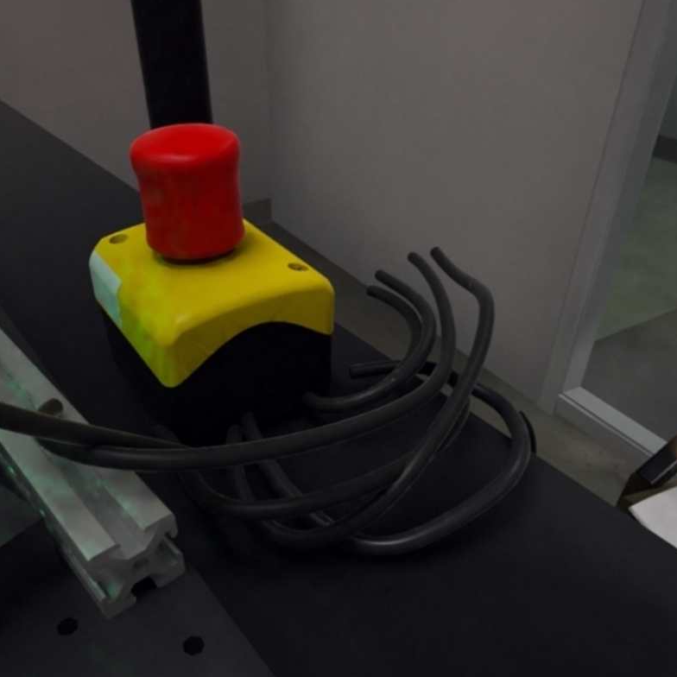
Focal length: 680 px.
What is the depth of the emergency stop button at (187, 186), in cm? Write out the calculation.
True size ≈ 4.6 cm
Edge pixels: (182, 124), (194, 259)
Size in pixels = sqrt((194 - 182)^2 + (259 - 124)^2) = 136 px
Distance = focal length * true size / size in pixels = 680 * 4.6 / 136 = 23.0 cm
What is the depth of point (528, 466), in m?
0.249
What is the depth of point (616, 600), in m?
0.203
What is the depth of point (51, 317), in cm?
34.6
